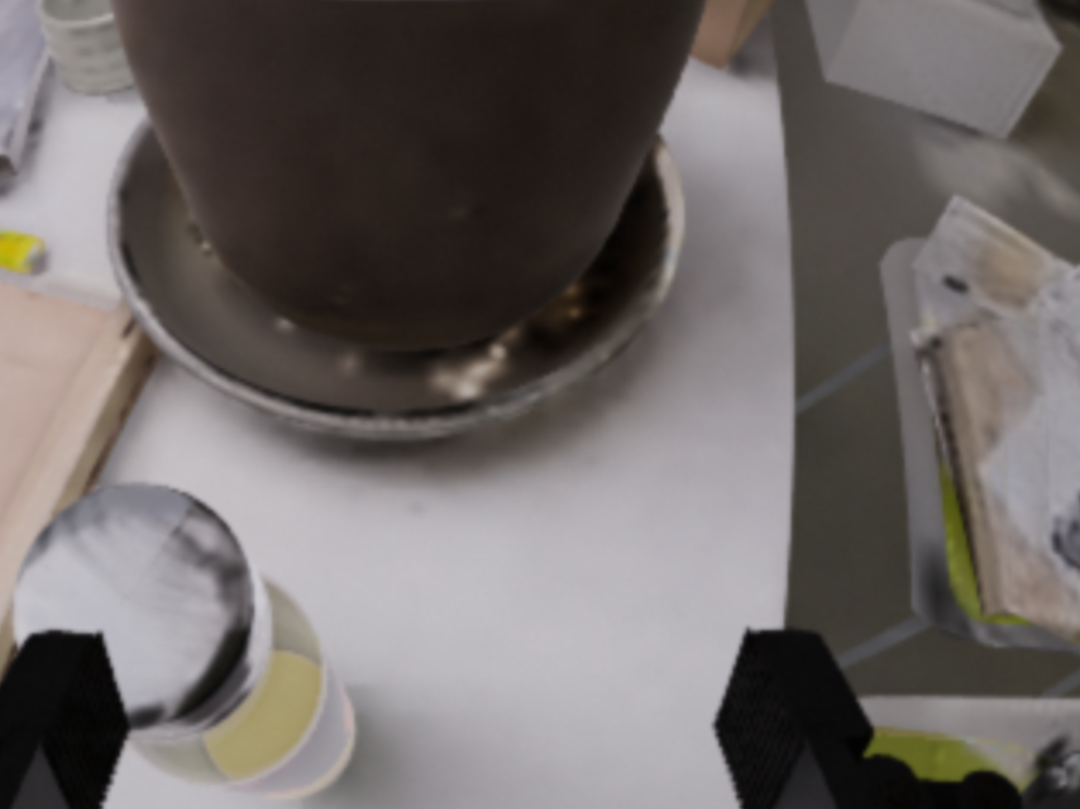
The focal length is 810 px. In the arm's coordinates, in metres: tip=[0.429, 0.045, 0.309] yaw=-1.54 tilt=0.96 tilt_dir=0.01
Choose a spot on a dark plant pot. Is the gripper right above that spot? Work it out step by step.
Dark plant pot: at (428, 84)
Spot straight below the gripper: (410, 775)
Error right in the image ≈ 0.001 m
Error up in the image ≈ 0.156 m
Image right, in the arm's axes = (cos(yaw), sin(yaw)) = (cos(-1.54), sin(-1.54)) = (0.031, -1.000)
Image up, in the arm's axes = (-sin(yaw), cos(yaw)) = (1.000, 0.031)
Move = error right × image right + error up × image up = 0.001 × (0.031, -1.000) + 0.156 × (1.000, 0.031) = (0.156, 0.004) m
Goal = tip + move = (0.429, 0.045) + (0.156, 0.004) = (0.585, 0.049) m
Distance to move = √(0.156² + 0.004²) = 0.156 m
Lined up (within 0.02 m)? 0.156 ≥ 0.02, so no
